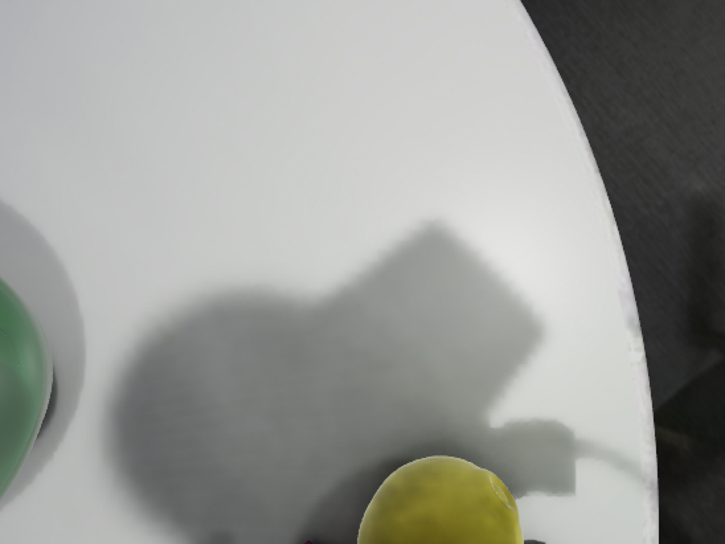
Which is closer: the spot at pixel (45,418), the spot at pixel (271,19)? Format: JSON
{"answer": "spot at pixel (271,19)"}
what's the real distance the spot at pixel (45,418) to the spot at pixel (163,77)
Measure in centimeters. Format: JSON
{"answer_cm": 15.7}
Is the spot at pixel (551,230) located more distant from the camera compared to the spot at pixel (54,371)? Format: JSON
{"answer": false}
What depth does the camera see the spot at pixel (98,49) at (centimeters)? Format: JSON
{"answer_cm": 21.8}
